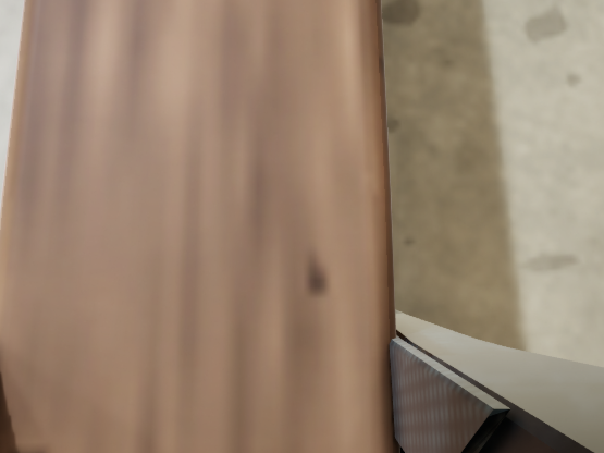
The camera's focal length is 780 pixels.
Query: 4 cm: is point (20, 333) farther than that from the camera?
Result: Yes.
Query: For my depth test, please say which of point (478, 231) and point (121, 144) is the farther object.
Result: point (478, 231)
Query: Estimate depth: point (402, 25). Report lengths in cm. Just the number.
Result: 15.7
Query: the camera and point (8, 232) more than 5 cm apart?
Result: Yes.
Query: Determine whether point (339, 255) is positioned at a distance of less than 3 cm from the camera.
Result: No.
